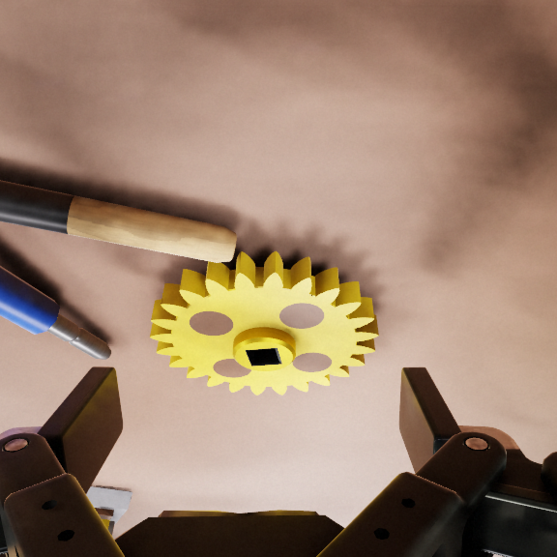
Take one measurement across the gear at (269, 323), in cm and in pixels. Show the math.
Actual span ≈ 7.3 cm
Endpoints: (152, 323), (376, 323)
Apparent span = 376 - 152 = 224 px
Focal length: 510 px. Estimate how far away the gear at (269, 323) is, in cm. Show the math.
Depth = focal length * actual span / apparent span = 510 * 7.3 / 224 = 16.6 cm
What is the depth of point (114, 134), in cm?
12.3
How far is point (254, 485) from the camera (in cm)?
33.2
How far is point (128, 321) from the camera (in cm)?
18.5
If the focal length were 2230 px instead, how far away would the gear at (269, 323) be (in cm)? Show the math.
Depth = focal length * actual span / apparent span = 2230 * 7.3 / 224 = 72.7 cm
